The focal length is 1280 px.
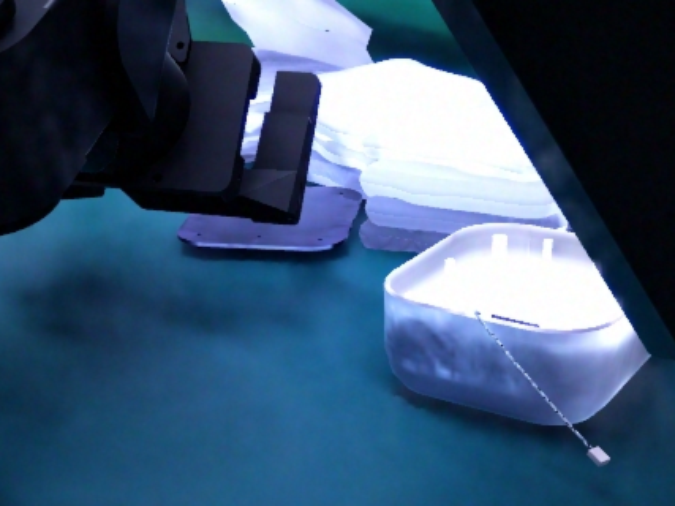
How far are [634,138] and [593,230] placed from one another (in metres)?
0.035

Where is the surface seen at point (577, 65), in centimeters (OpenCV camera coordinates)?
(4.0, -3.1, 21.2)

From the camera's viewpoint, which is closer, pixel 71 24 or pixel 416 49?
pixel 71 24

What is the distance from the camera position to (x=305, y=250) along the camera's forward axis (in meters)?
0.610

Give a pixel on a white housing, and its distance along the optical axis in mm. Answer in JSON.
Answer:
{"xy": [481, 286], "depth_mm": 545}

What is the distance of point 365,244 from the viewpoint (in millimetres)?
630

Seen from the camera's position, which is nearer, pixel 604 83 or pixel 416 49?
pixel 604 83

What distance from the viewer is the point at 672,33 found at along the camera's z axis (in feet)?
0.662

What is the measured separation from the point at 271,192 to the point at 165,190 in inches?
1.68

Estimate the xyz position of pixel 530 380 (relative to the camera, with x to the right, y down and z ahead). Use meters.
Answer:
(0.064, 0.042, 0.424)

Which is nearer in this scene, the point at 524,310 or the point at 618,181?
the point at 618,181

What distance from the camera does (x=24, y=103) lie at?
1.284 feet

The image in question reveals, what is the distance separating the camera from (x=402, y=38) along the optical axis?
3.893 feet

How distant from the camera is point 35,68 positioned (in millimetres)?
392

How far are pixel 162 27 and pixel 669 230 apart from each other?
0.900 ft

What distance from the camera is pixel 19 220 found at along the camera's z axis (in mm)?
417

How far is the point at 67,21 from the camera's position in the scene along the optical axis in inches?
16.11

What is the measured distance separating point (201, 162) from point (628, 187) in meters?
0.307
